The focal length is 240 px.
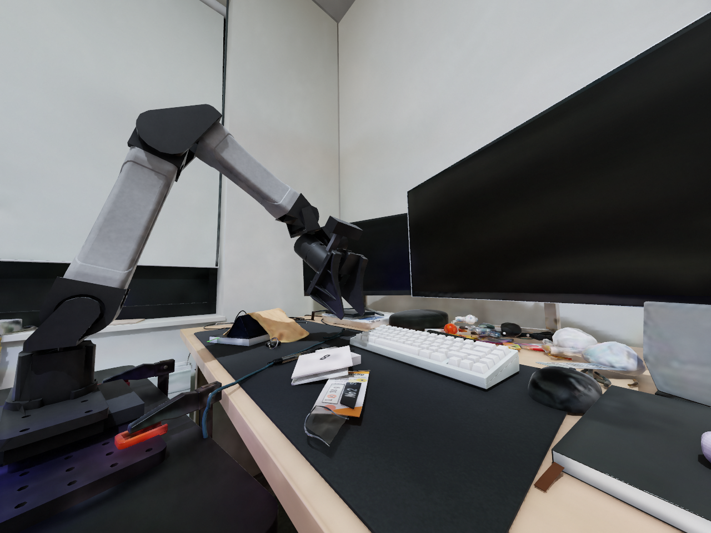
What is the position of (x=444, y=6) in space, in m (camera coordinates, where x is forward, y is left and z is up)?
(1.074, -0.407, 1.187)

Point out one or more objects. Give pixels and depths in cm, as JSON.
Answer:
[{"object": "black computer mouse", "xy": [556, 381], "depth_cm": 28.5}, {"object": "dark pouch", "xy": [245, 328], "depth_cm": 59.6}, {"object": "white keyboard", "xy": [473, 370], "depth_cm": 34.0}, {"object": "blue cable", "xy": [204, 435], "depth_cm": 28.2}]

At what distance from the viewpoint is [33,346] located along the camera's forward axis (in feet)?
0.847

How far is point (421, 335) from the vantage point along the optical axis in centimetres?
50.9

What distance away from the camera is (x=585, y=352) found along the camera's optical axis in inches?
15.89

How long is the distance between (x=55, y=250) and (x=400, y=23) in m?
1.875

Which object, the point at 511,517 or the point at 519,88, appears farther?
the point at 519,88

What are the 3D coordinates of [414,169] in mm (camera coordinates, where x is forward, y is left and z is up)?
(1162, -289, 478)

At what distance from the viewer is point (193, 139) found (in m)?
0.368

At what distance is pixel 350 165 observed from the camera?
1.539 meters

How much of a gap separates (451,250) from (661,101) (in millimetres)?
438

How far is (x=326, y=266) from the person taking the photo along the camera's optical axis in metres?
0.436

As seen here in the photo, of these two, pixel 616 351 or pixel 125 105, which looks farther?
pixel 125 105

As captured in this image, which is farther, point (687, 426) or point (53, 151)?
point (53, 151)

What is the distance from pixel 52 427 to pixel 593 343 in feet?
2.492

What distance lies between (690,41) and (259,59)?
1.620 meters

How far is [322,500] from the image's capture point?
164 mm

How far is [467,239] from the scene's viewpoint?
65.1 cm
